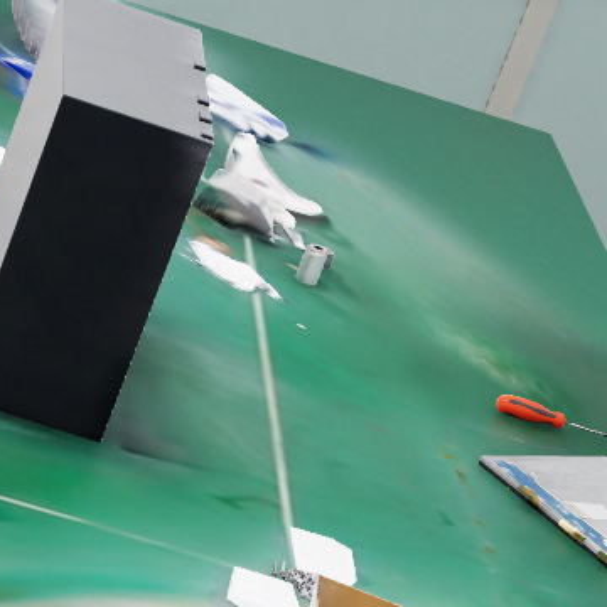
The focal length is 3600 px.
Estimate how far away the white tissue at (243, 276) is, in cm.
480.0
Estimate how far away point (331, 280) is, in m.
4.646
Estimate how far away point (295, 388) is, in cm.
424.1
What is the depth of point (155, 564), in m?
3.646
